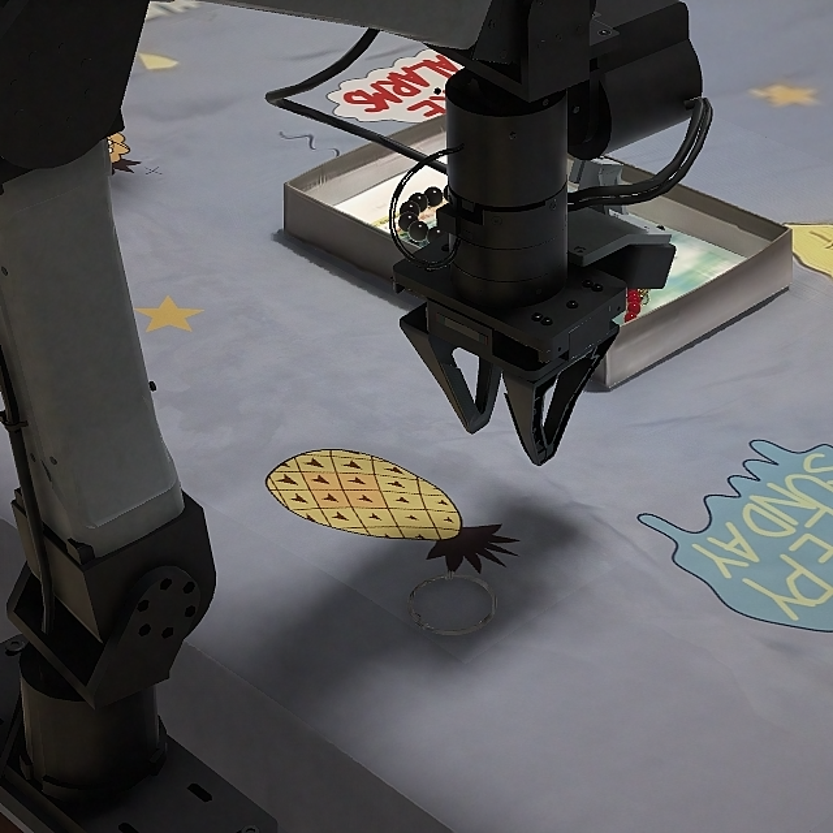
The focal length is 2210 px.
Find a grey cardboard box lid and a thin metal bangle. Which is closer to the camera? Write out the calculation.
Grey cardboard box lid: pixel (711, 218), depth ~ 147.8 cm
Thin metal bangle: pixel (486, 586), depth ~ 115.8 cm
Depths: 115.8 < 147.8
Closer to the camera: thin metal bangle
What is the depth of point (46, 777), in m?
1.02
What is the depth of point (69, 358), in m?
0.91
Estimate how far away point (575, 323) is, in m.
1.05
